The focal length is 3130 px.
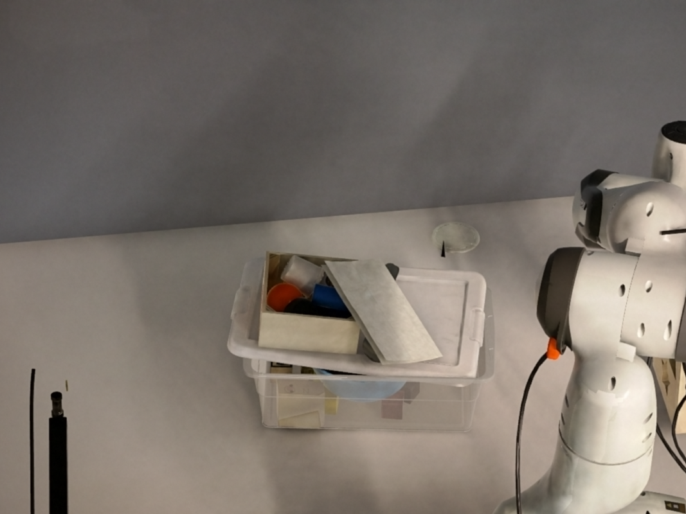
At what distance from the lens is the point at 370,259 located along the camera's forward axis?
422.7cm

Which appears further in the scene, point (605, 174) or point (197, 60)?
point (197, 60)

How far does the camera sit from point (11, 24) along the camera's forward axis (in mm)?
4289

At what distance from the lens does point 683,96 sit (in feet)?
14.923

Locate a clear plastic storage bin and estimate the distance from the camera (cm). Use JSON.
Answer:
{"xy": [373, 407], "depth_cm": 420.2}

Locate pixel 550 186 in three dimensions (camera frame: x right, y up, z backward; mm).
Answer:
(307, 104, -4619)

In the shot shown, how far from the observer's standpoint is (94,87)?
437.8cm

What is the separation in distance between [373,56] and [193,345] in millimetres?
482

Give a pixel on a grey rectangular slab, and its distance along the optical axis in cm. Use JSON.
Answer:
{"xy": [377, 299], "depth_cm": 417.9}

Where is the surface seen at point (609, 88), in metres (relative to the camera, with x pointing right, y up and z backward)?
(0.385, 0.244, -4.518)

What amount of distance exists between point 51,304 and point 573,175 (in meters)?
0.798

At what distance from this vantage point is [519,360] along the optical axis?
435.0 cm

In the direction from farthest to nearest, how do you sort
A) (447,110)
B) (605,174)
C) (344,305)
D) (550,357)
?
1. (447,110)
2. (344,305)
3. (605,174)
4. (550,357)

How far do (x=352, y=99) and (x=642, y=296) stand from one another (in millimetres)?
1057

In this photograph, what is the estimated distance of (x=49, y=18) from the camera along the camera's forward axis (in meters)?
4.293

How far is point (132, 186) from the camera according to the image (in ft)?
14.762

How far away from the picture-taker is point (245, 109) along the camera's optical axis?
444.3 centimetres

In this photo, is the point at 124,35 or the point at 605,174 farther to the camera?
the point at 124,35

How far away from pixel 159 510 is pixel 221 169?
1.999 feet
